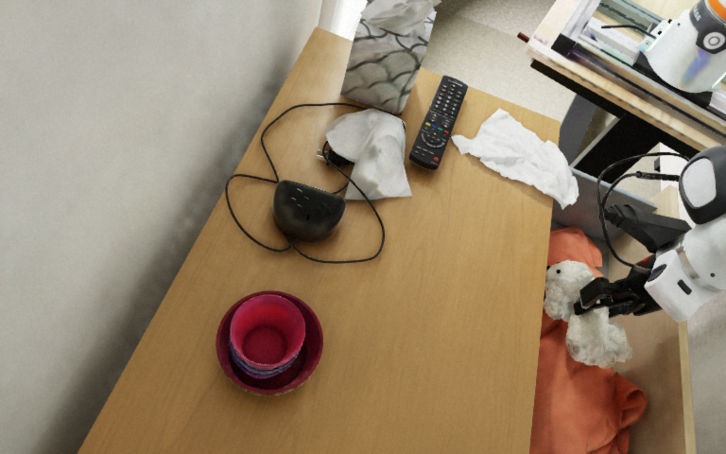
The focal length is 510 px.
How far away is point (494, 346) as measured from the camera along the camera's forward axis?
69.2cm

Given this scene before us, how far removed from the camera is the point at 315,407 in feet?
1.970

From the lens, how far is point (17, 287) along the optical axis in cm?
39.6

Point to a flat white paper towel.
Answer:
[538,157]

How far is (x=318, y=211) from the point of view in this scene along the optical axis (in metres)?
0.686

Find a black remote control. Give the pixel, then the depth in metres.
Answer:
(447,91), 0.887 metres

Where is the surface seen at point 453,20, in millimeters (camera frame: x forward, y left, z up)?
(2295, -402, 921)

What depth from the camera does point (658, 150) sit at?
82.95 inches

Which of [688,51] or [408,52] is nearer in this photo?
[408,52]

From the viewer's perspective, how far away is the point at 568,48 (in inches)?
43.23

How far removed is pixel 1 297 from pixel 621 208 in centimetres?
74.8

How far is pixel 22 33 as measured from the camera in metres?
0.304

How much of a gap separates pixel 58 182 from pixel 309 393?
0.357 metres

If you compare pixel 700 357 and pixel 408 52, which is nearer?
pixel 408 52

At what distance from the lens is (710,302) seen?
1.403 meters

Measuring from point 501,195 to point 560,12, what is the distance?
0.621m

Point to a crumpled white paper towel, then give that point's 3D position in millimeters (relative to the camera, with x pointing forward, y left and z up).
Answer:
(367, 130), at (795, -7, 150)

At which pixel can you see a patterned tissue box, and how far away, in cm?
(377,62), 78.9 cm

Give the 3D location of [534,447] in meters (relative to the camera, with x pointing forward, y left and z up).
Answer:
(0.812, -0.271, -0.348)

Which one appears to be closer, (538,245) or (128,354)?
(128,354)

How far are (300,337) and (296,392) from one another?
0.105 metres
